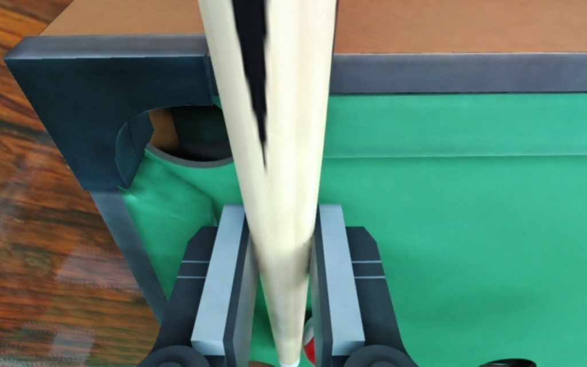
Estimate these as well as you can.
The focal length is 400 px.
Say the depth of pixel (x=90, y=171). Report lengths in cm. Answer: 9.8 centimeters.
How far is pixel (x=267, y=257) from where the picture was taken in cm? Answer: 8.5 centimeters.
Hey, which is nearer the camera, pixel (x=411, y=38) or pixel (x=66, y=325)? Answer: Pixel (x=411, y=38).
